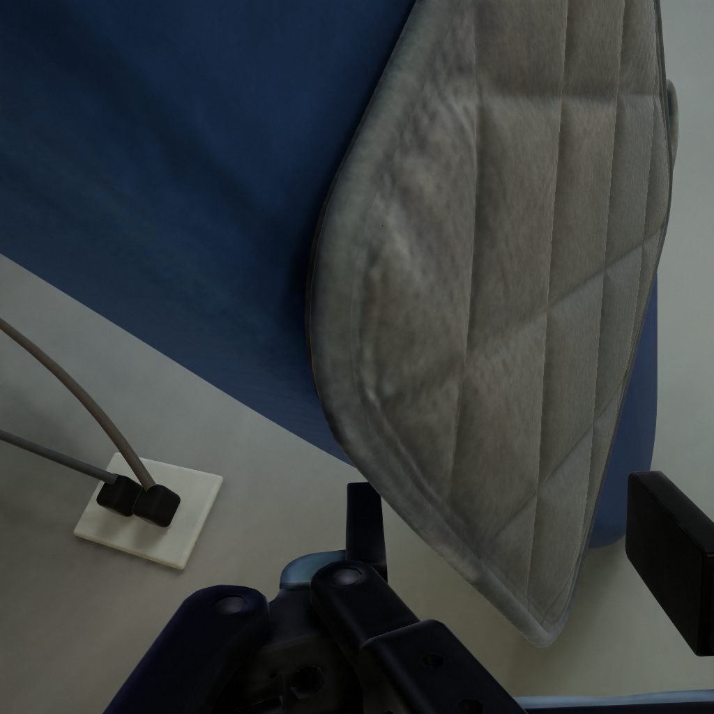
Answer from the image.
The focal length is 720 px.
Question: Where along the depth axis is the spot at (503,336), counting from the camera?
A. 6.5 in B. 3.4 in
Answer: A. 6.5 in

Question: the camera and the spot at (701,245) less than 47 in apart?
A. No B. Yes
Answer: B. Yes

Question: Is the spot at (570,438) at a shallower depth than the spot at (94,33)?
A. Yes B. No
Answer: B. No

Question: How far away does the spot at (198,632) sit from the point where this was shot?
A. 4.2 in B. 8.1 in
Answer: A. 4.2 in

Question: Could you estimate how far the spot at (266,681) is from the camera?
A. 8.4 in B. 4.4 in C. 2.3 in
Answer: B. 4.4 in

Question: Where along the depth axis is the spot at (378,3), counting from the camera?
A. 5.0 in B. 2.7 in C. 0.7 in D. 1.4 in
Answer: A. 5.0 in

